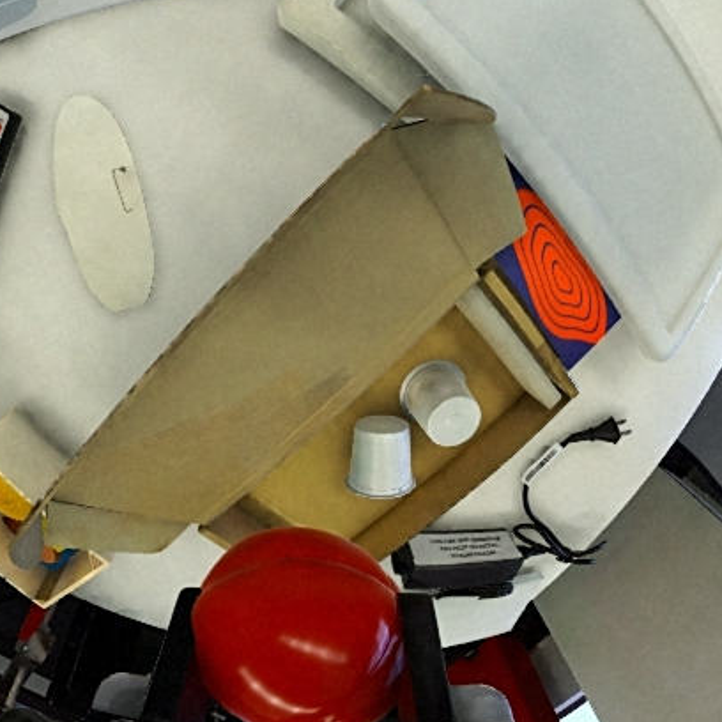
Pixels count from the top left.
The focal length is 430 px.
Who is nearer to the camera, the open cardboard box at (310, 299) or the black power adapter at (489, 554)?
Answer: the open cardboard box
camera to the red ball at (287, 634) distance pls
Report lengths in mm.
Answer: 70 millimeters
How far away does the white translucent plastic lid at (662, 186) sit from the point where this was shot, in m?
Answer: 0.236 meters
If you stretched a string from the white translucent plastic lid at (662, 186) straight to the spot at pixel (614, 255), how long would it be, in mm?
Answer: 72 millimeters
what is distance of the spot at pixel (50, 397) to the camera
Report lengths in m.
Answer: 0.271 meters
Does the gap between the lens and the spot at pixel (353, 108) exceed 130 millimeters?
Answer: yes
